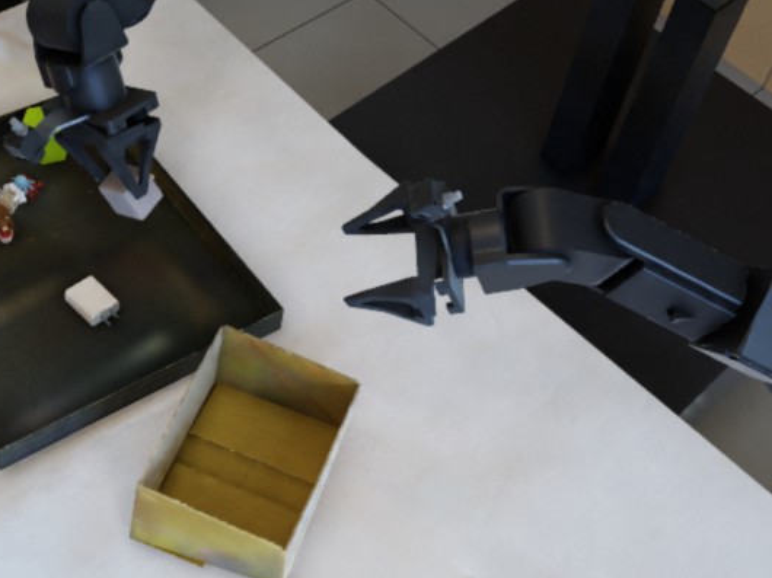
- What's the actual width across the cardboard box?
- 15 cm.
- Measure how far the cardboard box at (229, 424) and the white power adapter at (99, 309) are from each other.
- 19 cm.
